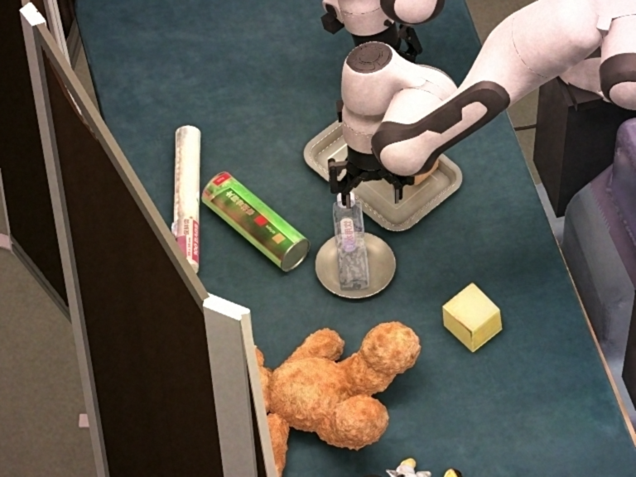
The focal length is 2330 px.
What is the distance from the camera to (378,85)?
350.2cm

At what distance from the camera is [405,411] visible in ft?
12.144

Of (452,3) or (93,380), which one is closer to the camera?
(93,380)

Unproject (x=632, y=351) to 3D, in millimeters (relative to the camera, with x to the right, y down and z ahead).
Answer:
(541, 195, 4008)

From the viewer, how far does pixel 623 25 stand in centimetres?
325.8

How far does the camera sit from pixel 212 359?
8.838 ft

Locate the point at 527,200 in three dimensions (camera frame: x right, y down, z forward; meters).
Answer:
(0.355, -0.064, 3.933)

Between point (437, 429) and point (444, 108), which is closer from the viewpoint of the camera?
point (444, 108)

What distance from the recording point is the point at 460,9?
13.707 ft

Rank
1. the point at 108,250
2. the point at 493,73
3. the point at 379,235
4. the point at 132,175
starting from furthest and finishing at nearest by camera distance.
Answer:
the point at 379,235 > the point at 493,73 > the point at 108,250 > the point at 132,175

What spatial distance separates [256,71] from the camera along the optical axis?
13.472ft

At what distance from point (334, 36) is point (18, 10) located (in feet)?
2.036

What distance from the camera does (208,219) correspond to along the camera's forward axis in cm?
392.5

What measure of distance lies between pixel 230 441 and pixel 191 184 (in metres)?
1.138

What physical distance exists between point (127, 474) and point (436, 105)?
2.388ft

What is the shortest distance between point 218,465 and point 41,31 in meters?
0.593

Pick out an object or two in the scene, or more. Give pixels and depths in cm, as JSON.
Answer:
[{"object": "green chips can", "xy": [228, 202], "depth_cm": 387.0}, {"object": "clear water bottle", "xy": [355, 246], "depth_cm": 381.9}, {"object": "yellow cube", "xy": [484, 316], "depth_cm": 373.0}, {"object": "brown teddy bear", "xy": [342, 416], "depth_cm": 355.1}]

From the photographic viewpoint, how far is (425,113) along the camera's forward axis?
3.475 m
